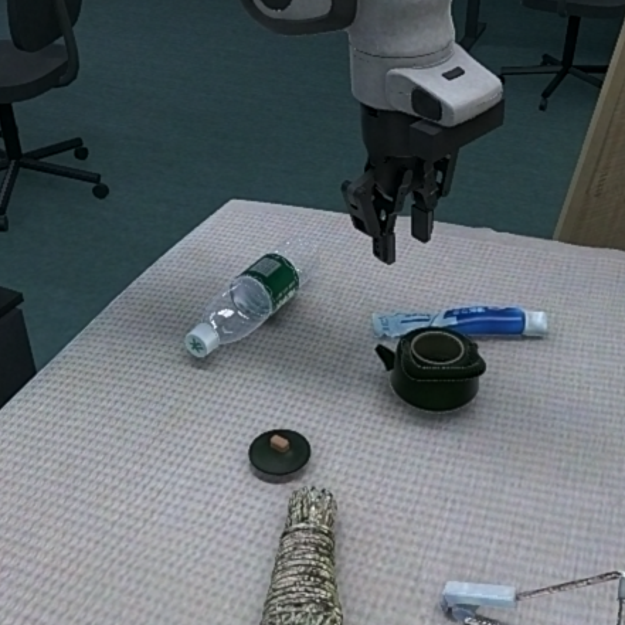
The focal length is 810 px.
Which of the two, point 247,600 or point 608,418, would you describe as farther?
point 608,418

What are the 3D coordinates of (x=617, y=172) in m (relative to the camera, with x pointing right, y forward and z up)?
(0.538, 1.394, 0.247)

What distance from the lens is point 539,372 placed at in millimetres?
913

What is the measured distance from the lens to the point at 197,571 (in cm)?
70.2

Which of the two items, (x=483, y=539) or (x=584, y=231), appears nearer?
(x=483, y=539)

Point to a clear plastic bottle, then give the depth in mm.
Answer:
(301, 261), 1018 mm

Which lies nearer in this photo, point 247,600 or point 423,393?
point 247,600

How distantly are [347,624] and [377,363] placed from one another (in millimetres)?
335

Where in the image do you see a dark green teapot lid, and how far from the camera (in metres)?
(284, 454), 0.787 metres

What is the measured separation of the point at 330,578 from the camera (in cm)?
65.1

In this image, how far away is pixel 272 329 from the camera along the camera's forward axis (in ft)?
3.232

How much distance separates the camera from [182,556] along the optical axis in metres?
0.715

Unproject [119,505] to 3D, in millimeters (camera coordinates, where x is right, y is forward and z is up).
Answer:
(-177, 763, -177)

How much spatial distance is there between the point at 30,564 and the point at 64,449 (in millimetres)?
135

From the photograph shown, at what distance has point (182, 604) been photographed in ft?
2.220

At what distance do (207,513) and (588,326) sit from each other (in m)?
0.521

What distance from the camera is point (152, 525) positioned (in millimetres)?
744

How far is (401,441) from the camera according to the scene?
0.827m

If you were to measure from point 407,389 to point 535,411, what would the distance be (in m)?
0.140
